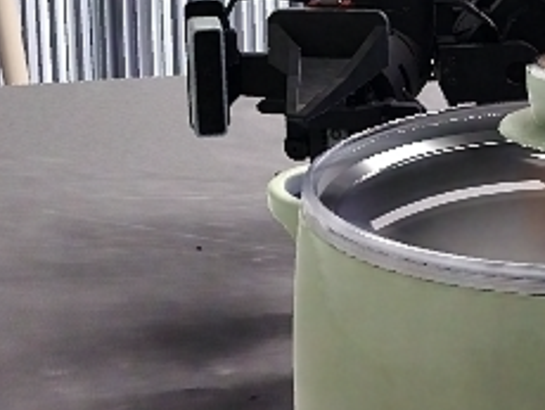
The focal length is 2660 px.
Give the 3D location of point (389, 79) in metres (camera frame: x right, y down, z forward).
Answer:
(0.059, -0.064, 1.348)

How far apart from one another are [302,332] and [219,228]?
40.8cm

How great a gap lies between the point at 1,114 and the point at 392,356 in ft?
2.433

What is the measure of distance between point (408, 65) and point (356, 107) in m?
0.055

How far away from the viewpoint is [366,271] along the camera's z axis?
3.524ft

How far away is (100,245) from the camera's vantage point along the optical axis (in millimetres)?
1513

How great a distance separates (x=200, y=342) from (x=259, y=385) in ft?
0.219

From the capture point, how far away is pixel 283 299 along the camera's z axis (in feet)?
4.665

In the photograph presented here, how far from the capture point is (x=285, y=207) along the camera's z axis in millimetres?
1196

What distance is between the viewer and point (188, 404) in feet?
4.232

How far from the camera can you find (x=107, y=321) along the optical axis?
1399mm

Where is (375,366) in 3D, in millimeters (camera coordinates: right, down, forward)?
(42, 65, 1078)

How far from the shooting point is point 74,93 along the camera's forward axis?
5.939 ft

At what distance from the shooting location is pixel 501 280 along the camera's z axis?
103.7 centimetres
